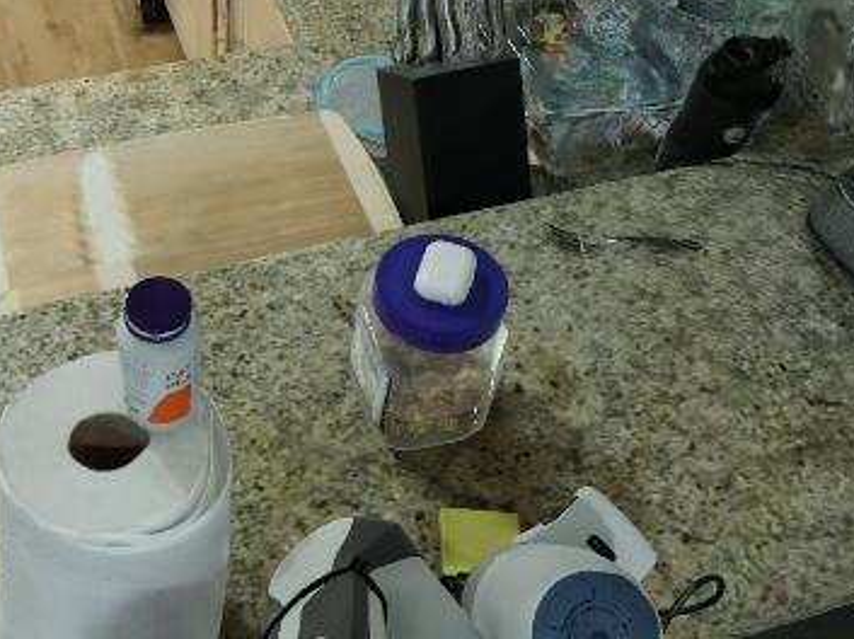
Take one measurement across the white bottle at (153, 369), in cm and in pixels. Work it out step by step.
Actual size ≈ 4.7 cm
Edge pixels: (120, 369), (200, 369)
Apparent size = 200 - 120 = 80 px
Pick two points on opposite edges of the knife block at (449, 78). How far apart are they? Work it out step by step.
Actual size ≈ 16.7 cm
Edge pixels: (377, 85), (522, 73)
Apparent size = √((522 - 377)² + (85 - 73)²) = 145 px
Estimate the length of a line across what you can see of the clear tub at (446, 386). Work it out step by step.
Actual size ≈ 13.4 cm
Edge pixels: (351, 349), (493, 396)
Apparent size = √((493 - 351)² + (396 - 349)²) = 150 px
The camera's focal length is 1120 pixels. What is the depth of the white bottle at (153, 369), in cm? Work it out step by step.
Depth = focal length × actual size / apparent size = 1120 × 4.7 / 80 = 65.8 cm
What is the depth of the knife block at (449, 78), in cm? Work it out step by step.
Depth = focal length × actual size / apparent size = 1120 × 16.7 / 145 = 129.0 cm
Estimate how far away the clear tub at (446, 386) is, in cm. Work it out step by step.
Depth = focal length × actual size / apparent size = 1120 × 13.4 / 150 = 100.1 cm
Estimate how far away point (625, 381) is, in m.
1.08
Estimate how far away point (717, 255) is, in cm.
119.1
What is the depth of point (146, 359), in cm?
63.8
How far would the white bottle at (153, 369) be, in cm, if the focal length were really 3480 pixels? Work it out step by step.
Depth = focal length × actual size / apparent size = 3480 × 4.7 / 80 = 204.4 cm
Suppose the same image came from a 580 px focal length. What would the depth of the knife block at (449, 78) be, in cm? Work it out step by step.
Depth = focal length × actual size / apparent size = 580 × 16.7 / 145 = 66.8 cm
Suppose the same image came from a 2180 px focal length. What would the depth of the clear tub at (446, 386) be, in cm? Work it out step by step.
Depth = focal length × actual size / apparent size = 2180 × 13.4 / 150 = 194.7 cm
